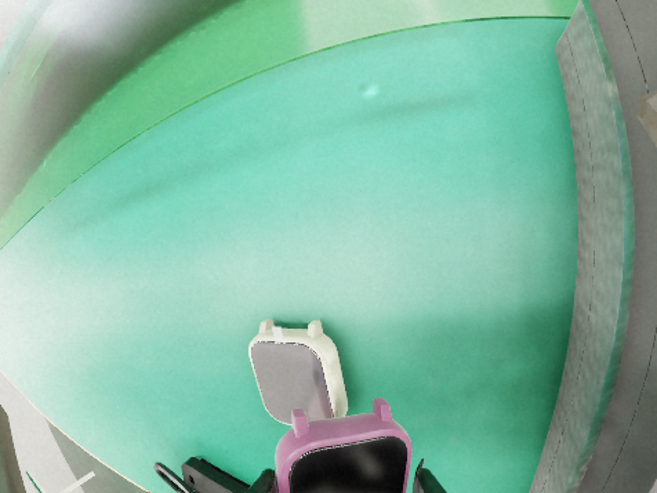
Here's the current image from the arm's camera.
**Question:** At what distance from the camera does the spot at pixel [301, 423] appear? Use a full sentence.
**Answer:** Seen from the camera, the spot at pixel [301, 423] lies at a depth of 7.5 centimetres.

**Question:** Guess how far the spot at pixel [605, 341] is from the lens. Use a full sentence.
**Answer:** The camera is separated from the spot at pixel [605, 341] by 7.1 centimetres.

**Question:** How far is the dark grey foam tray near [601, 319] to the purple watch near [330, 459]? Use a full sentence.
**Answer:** The 3D distance between the dark grey foam tray near [601, 319] and the purple watch near [330, 459] comes to 9.7 centimetres.

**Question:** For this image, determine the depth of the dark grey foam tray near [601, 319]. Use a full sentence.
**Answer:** Relative to the camera, the dark grey foam tray near [601, 319] sits at a depth of 7.6 centimetres.

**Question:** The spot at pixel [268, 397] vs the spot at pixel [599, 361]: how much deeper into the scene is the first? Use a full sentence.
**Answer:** Taking the spot at pixel [599, 361] as the reference, the spot at pixel [268, 397] is farther away by 6.4 centimetres.

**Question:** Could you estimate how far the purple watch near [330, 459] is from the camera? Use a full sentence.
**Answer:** Seen from the camera, the purple watch near [330, 459] lies at a depth of 7.0 centimetres.

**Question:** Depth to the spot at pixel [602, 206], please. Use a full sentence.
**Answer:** Seen from the camera, the spot at pixel [602, 206] lies at a depth of 7.7 centimetres.

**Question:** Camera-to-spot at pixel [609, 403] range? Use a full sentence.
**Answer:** The spot at pixel [609, 403] sits 6.5 centimetres from the camera.

